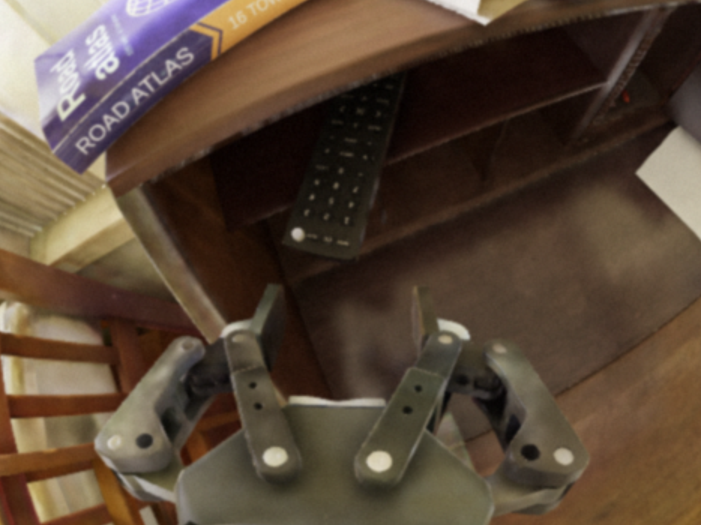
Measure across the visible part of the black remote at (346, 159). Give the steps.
Physical span ≈ 4.9 cm
Edge pixels: (313, 150), (382, 169)
Span in pixels = sqrt((382 - 313)^2 + (169 - 150)^2) = 72 px
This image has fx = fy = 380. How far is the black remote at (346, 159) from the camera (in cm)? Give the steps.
Distance = focal length * physical span / span in pixels = 380 * 4.9 / 72 = 25.9 cm
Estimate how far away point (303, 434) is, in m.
0.095
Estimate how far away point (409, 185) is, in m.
0.414
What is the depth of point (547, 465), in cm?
7.9
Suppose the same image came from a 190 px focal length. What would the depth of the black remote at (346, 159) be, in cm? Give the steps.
Distance = focal length * physical span / span in pixels = 190 * 4.9 / 72 = 12.9 cm
